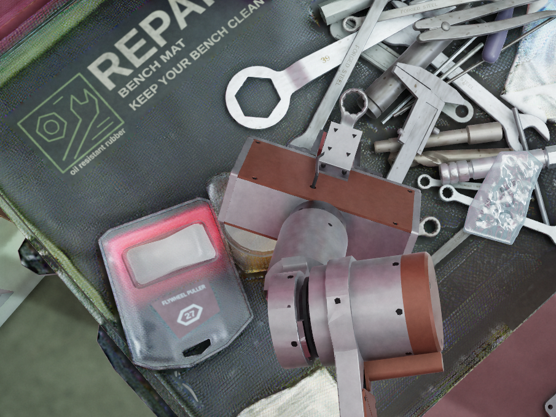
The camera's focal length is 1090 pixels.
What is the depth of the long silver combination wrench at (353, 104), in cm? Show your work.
Real size ≈ 3.4 cm
Endpoints: (353, 88), (353, 125)
Size in pixels = 125 − 88 = 37 px
Depth = focal length × real size / size in pixels = 1090 × 3.4 / 37 = 100.2 cm
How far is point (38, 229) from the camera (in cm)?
99.6
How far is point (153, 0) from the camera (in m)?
1.04
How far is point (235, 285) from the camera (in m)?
1.00
